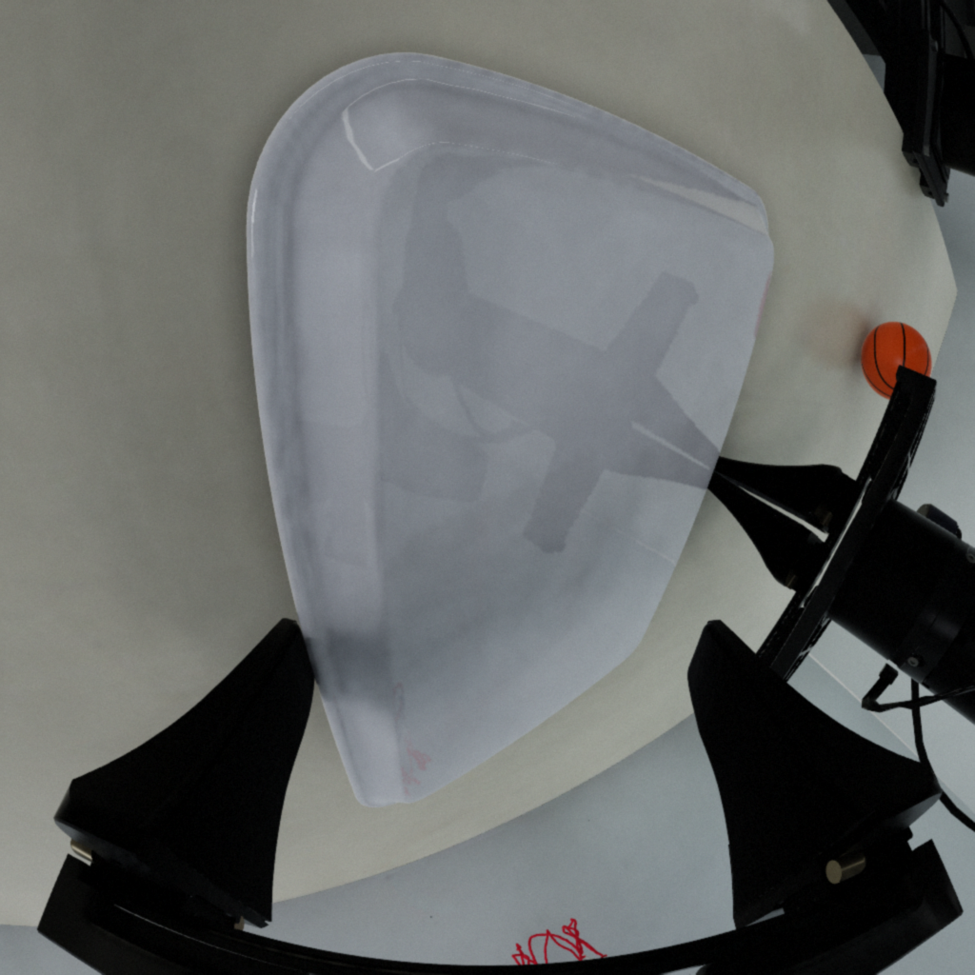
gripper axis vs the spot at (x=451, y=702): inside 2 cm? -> No
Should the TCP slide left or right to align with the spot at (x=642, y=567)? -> Right
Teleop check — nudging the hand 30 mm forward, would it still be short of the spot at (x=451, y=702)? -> No
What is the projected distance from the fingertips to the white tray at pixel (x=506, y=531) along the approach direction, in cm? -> 1.6 cm
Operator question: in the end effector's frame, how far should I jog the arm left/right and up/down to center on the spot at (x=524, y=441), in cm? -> Right 0.4 cm; up 5.4 cm
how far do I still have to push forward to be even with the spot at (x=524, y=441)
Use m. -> 0.015 m
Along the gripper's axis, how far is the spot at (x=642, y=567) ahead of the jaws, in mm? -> 75 mm
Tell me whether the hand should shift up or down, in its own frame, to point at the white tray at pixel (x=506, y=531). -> Up
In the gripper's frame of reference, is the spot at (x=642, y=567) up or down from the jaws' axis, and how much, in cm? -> Down 2.6 cm
